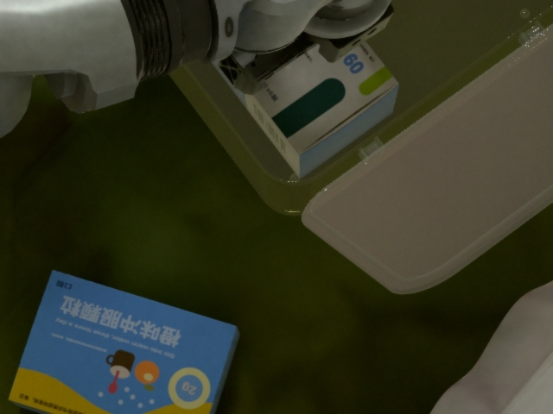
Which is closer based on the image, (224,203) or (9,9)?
(9,9)

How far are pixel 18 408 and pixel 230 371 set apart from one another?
0.123 metres

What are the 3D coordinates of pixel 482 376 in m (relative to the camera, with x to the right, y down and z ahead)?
(0.107, 0.088, 0.836)

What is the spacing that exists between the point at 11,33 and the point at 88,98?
45mm

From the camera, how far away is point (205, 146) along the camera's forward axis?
0.953 meters

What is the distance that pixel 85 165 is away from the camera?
95.1cm

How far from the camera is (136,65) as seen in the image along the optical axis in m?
0.643

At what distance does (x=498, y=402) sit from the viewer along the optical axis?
0.806 metres

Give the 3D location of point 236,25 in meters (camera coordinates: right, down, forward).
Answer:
(-0.017, -0.075, 0.660)

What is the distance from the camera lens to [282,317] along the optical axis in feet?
3.054

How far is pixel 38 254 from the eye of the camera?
941 millimetres

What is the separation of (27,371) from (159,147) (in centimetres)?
15.8

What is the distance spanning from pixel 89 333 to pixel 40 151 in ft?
0.412

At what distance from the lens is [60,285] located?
89.8 cm

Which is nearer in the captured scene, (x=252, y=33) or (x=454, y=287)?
(x=252, y=33)

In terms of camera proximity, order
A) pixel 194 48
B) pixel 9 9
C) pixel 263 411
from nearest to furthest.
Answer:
1. pixel 9 9
2. pixel 194 48
3. pixel 263 411

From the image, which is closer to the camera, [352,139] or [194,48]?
[194,48]

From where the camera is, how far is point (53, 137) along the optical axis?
3.134 ft

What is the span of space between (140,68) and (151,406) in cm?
29.1

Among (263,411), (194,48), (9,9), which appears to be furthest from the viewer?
(263,411)

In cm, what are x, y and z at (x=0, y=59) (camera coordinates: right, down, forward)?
(-10.5, -5.6, 61.2)

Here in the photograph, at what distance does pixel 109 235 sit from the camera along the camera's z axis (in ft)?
3.092

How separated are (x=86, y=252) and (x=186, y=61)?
0.295m
